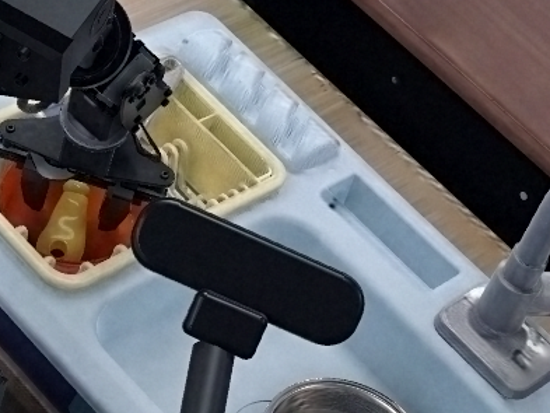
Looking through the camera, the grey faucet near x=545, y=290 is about 112.9 cm away.
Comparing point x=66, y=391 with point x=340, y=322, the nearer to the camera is point x=340, y=322.
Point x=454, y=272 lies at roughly 117.9 cm from the camera.
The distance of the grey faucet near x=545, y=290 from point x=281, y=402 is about 16.8 cm.
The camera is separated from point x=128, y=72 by 97.3 cm.
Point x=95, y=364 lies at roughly 105.0 cm from the camera.
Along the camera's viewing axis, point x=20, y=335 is 111.0 cm out.
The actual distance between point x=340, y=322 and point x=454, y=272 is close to 48.2 cm.
